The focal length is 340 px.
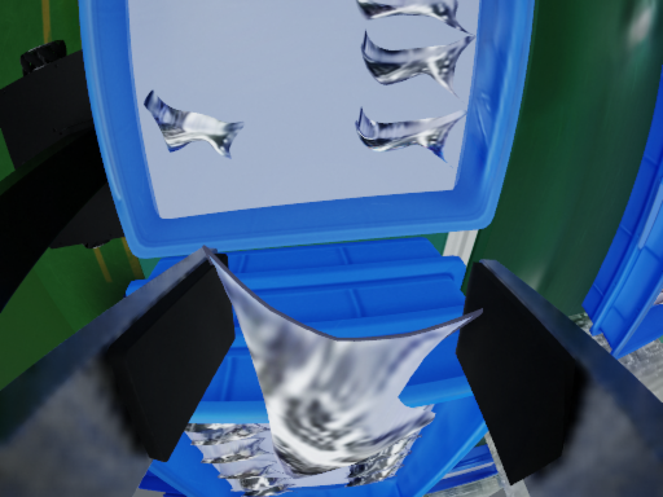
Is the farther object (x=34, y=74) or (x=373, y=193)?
(x=34, y=74)

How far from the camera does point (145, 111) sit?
27.1cm

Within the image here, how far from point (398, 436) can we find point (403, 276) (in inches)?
9.60

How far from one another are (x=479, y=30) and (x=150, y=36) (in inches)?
12.22

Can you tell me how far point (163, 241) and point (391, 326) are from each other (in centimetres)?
23.6

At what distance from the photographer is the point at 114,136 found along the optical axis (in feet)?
0.80

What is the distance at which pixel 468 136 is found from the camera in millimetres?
325

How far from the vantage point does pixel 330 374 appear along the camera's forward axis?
77mm

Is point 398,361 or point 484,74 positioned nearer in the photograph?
point 398,361

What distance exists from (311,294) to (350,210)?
0.306 ft

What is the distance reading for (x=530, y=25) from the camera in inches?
8.09

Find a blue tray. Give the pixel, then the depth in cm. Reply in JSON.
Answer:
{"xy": [99, 17], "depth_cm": 18.0}

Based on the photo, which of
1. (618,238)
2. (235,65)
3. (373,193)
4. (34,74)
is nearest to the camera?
(235,65)

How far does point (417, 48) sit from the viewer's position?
266 mm

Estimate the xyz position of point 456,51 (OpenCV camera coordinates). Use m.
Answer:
(0.114, -0.180, 0.255)

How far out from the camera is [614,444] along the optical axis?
0.02 meters

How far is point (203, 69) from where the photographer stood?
10.16 inches

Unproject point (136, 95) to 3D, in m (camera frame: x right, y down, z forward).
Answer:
(-0.186, -0.146, 0.261)
